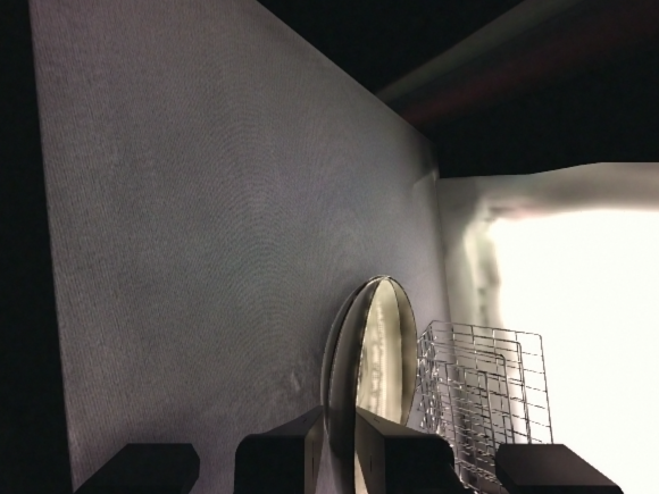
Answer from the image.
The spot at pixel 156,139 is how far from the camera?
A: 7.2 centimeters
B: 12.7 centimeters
B
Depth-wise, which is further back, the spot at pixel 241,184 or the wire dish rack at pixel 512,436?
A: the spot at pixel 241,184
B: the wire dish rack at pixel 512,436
B
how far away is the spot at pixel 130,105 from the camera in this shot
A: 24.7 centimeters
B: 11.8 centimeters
B
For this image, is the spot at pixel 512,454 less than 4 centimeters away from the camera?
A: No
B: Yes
A
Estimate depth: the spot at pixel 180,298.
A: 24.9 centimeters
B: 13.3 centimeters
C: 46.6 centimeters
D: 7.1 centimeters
B
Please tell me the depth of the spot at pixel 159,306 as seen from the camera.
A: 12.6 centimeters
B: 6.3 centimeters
A
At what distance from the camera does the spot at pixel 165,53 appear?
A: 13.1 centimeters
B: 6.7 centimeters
A
